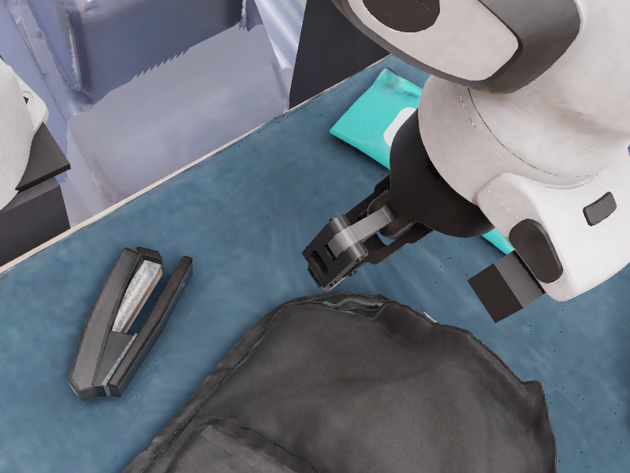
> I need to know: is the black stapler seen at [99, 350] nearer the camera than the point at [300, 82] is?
Yes.
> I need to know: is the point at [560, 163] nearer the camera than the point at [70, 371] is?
Yes.
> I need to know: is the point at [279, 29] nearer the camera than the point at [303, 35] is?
No.
